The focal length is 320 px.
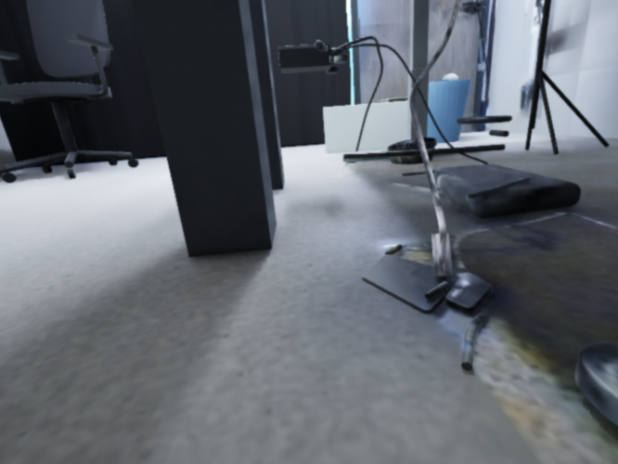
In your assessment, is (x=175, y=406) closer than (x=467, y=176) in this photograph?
Yes

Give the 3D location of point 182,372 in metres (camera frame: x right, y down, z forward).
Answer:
(-0.113, 0.126, 0.296)

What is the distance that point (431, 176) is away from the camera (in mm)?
406

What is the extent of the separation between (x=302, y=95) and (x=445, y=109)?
1.11 m

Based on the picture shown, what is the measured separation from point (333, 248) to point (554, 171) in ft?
2.83

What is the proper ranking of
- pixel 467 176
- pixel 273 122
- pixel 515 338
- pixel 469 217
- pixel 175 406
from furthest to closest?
1. pixel 273 122
2. pixel 467 176
3. pixel 469 217
4. pixel 515 338
5. pixel 175 406

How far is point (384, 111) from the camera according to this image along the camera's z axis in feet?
5.93

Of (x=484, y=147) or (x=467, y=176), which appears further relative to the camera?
(x=467, y=176)

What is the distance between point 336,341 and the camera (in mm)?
314

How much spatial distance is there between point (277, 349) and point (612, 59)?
2.22m

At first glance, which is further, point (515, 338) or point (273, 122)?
point (273, 122)

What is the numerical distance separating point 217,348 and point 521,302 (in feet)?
1.08

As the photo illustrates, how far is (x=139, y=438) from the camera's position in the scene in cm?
23.9

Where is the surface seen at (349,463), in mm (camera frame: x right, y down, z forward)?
(26, 146, 204)

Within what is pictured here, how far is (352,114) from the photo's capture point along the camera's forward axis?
1839mm

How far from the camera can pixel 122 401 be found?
0.895ft

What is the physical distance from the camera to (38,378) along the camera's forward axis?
1.017 ft

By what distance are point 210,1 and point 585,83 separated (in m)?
2.17

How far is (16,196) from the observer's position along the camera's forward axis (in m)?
1.33

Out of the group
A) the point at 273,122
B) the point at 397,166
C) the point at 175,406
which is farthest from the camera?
the point at 397,166

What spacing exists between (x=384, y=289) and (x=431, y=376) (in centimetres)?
13.5

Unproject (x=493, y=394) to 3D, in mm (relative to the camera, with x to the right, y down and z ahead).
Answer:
(141, 123, 238)

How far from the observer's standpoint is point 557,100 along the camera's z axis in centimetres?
187.9
